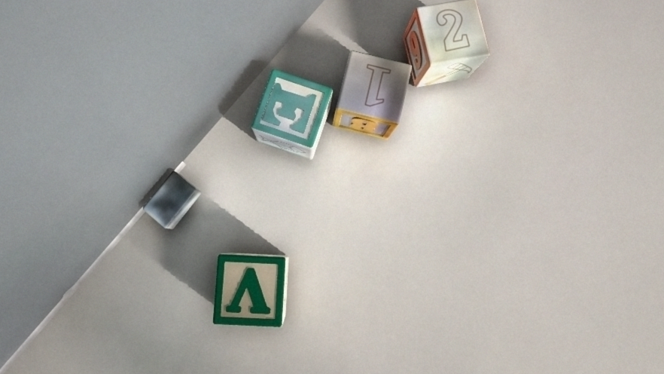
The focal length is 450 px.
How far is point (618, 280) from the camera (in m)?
0.23
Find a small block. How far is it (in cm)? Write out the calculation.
Pixel: (169, 211)
Endpoints: (156, 220), (188, 180)
Size in the image = √((188 − 156)² + (220 − 180)²) = 51 px
Real size ≈ 2.4 cm
Depth = focal length × real size / size in the image = 450 × 2.4 / 51 = 21.2 cm
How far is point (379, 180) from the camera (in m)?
0.23
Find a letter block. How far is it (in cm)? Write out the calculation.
Pixel: (257, 301)
Endpoints: (215, 288), (286, 291)
Size in the image = √((286 − 215)² + (291 − 288)²) = 71 px
Real size ≈ 3.1 cm
Depth = focal length × real size / size in the image = 450 × 3.1 / 71 = 19.6 cm
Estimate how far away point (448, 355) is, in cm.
22.3
